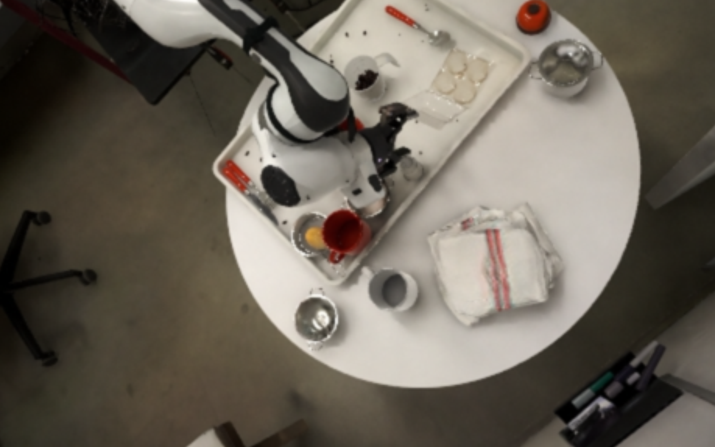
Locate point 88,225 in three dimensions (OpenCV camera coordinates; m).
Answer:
(-1.223, 0.007, 2.307)

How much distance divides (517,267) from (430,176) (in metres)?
0.261

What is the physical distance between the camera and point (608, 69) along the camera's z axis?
1020 mm

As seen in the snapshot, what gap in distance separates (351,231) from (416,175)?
7.47 inches

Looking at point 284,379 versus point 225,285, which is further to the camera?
point 225,285

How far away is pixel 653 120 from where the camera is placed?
164.6 cm

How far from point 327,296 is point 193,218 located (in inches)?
47.20

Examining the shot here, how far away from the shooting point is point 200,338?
2.030 m

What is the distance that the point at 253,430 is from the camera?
1896 mm

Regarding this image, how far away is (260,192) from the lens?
121.1 centimetres

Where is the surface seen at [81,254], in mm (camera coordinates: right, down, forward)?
(-1242, 141, 2290)

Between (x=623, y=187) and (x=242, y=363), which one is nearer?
(x=623, y=187)

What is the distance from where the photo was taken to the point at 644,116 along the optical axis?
5.435 feet

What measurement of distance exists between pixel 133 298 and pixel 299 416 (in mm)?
895

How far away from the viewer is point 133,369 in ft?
6.902

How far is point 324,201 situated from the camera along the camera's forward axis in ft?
3.810

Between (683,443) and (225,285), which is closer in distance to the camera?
(683,443)
